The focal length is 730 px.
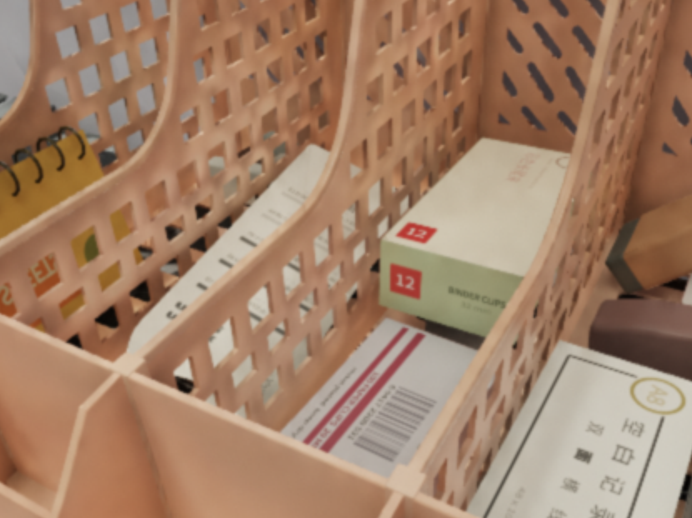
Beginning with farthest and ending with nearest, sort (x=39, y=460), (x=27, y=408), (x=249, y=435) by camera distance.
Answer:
1. (x=39, y=460)
2. (x=27, y=408)
3. (x=249, y=435)

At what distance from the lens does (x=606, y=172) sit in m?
0.279

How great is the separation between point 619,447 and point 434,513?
0.319 ft

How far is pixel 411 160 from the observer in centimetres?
32.0

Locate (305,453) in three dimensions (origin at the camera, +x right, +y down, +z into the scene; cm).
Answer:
(-0.9, 4.4, 16.2)

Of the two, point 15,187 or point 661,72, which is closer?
point 15,187

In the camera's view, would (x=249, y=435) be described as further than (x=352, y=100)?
No

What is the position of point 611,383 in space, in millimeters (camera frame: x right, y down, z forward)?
(88, 42, 245)

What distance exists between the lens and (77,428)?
0.177 metres

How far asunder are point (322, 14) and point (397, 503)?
0.951 feet

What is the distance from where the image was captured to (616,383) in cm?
24.5

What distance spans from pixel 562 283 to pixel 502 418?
0.192 ft

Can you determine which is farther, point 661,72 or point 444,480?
point 661,72

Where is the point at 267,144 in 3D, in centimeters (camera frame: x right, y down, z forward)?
(-3.9, -5.7, 36.4)

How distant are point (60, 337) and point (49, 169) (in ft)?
0.290

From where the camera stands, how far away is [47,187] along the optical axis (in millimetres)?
322

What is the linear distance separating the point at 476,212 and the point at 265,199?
0.368 ft

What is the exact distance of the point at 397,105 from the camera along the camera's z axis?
0.293 meters

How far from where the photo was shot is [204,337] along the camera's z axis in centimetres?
21.5

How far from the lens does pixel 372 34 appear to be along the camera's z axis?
260 mm

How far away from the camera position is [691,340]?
10.22 inches

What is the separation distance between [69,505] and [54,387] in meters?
0.042

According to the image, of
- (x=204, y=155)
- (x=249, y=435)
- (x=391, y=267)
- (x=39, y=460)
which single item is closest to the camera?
(x=249, y=435)
